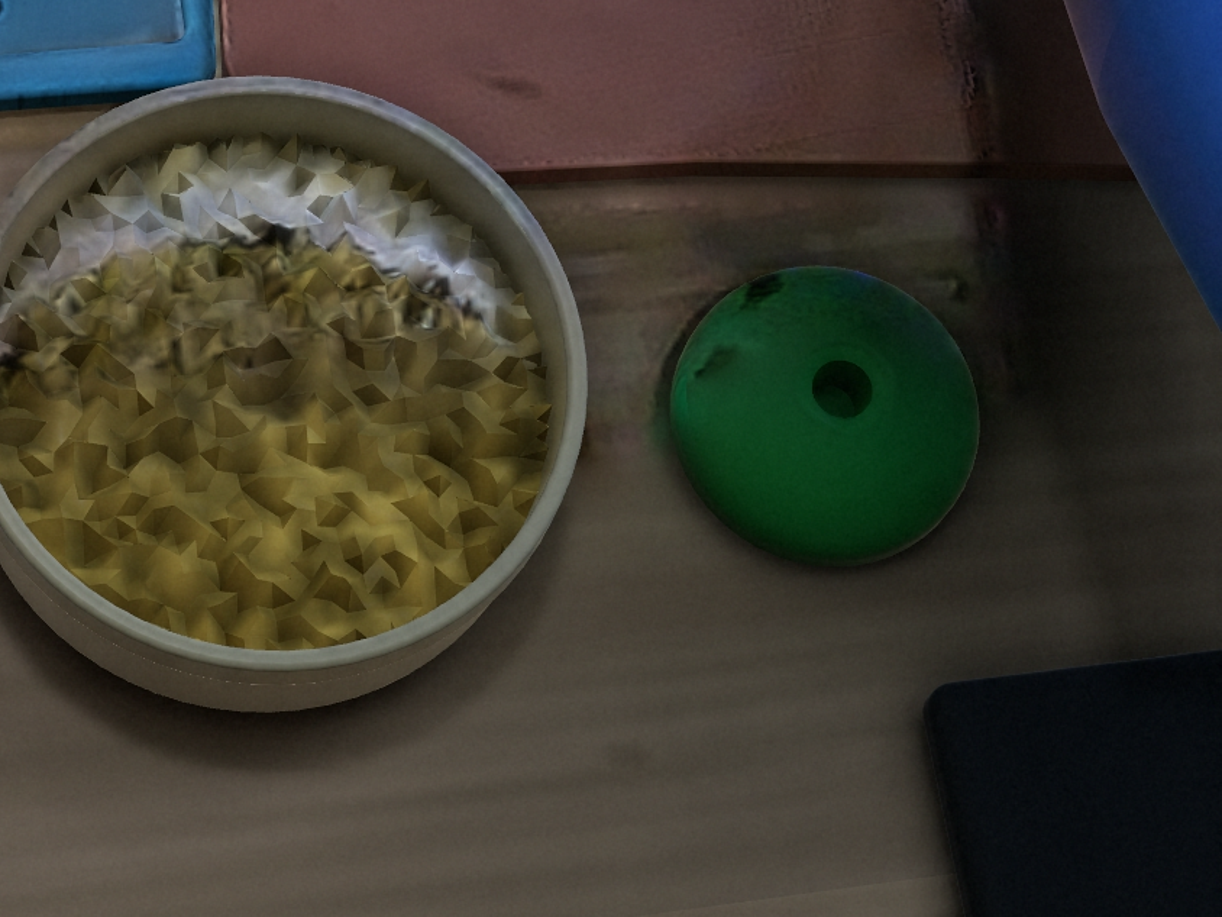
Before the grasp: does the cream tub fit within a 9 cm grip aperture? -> yep
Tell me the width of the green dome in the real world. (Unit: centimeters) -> 3.6 cm
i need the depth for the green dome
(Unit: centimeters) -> 39.7 cm
